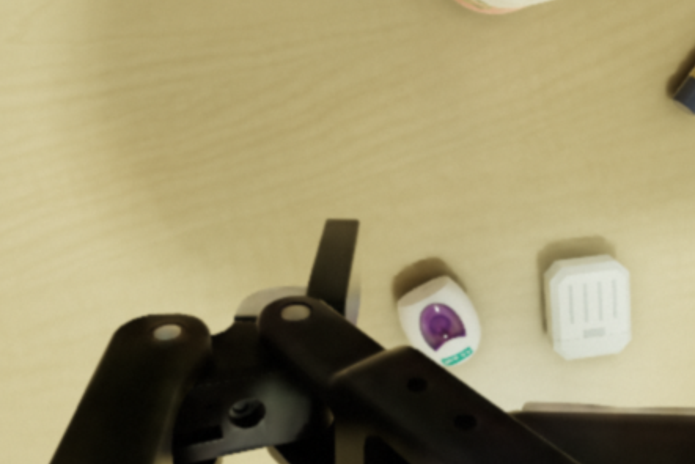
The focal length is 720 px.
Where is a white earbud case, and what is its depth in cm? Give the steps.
Pixel: (584, 331)
Endpoints: (584, 258), (591, 356)
Size in pixels = sqrt((591 - 584)^2 + (356 - 258)^2) = 98 px
Physical size: about 5.4 cm
Depth = focal length * physical size / size in pixels = 720 * 5.4 / 98 = 39.7 cm
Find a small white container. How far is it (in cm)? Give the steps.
Pixel: (458, 335)
Endpoints: (421, 284), (460, 363)
Size in pixels = sqrt((460 - 421)^2 + (363 - 284)^2) = 88 px
Physical size: about 4.7 cm
Depth = focal length * physical size / size in pixels = 720 * 4.7 / 88 = 38.5 cm
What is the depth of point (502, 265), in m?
0.399
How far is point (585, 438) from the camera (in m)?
0.095
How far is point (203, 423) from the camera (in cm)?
11.1
